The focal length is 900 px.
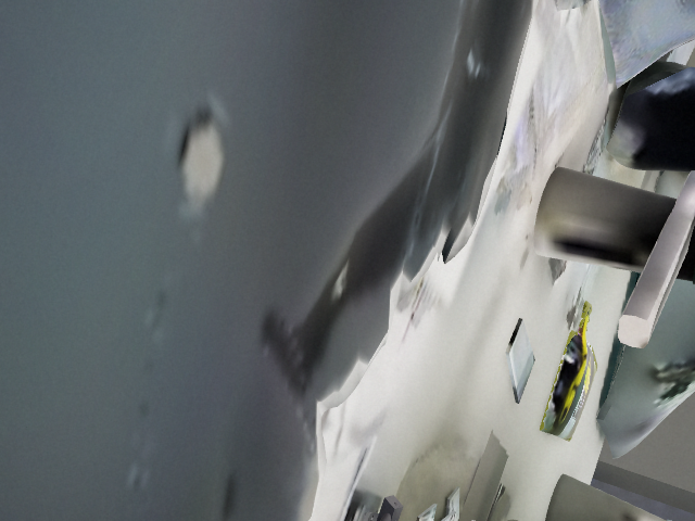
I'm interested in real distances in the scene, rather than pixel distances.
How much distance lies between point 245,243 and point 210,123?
0.136ft

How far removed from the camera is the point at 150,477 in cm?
23.5

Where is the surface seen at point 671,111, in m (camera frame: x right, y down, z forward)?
(0.247, -0.114, 0.686)

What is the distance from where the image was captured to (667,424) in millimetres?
1841

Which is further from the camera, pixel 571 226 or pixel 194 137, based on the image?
pixel 571 226

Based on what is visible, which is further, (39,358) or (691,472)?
(691,472)

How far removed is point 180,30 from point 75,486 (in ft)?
0.352

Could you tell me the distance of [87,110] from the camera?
18.1 cm

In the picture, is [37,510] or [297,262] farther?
[297,262]

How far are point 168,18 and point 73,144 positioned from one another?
0.118 feet

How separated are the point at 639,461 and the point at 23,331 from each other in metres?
1.821

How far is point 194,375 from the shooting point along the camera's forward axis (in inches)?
9.50

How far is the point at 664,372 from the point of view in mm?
1000

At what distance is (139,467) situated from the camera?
9.04 inches

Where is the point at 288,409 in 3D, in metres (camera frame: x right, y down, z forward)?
(-0.020, 0.049, 0.297)

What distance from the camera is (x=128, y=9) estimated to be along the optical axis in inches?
7.20

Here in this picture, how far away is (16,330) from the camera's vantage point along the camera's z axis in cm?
18.0

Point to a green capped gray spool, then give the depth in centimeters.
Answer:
[596, 208], 59.3 centimeters
